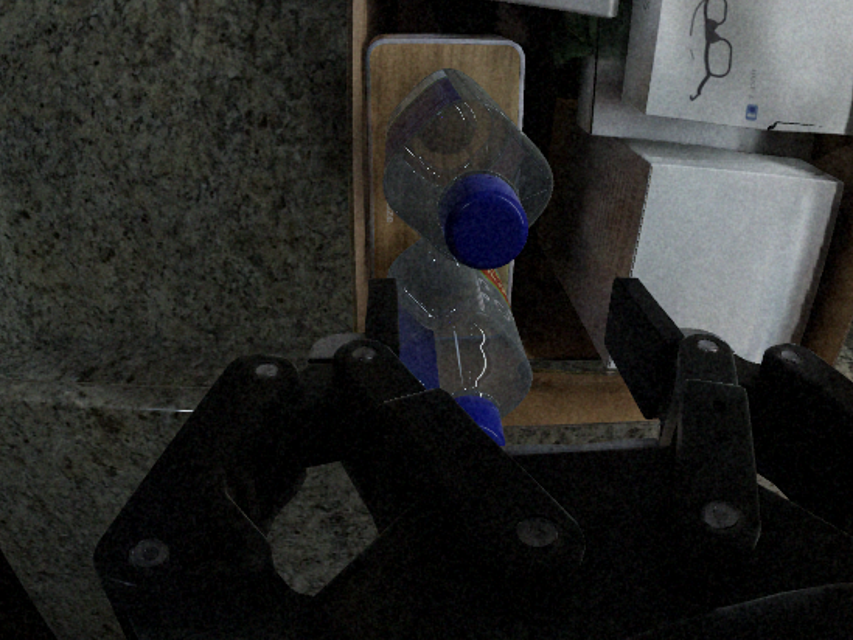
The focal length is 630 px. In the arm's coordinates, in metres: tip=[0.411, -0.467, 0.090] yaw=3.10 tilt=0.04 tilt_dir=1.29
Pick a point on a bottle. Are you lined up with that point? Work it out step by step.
Bottle: at (428, 134)
Spot straight below the gripper: (479, 234)
Gap right in the picture ≈ -0.015 m
Gap up in the picture ≈ 0.024 m
Picture right, in the arm's axes = (cos(yaw), sin(yaw)) = (cos(3.10), sin(3.10)) = (-0.999, 0.042)
Picture up, in the arm's axes = (-sin(yaw), cos(yaw)) = (-0.042, -0.999)
Move = gap right · picture right + gap up · picture up = -0.015 · (-0.999, 0.042) + 0.024 · (-0.042, -0.999) = (0.014, -0.025) m
Goal = tip + move = (0.411, -0.467) + (0.014, -0.025) = (0.425, -0.492) m
Length of the move = √(0.014² + (-0.025)²) = 0.029 m
Lined up (within 0.02 m)? 0.029 ≥ 0.02, so no
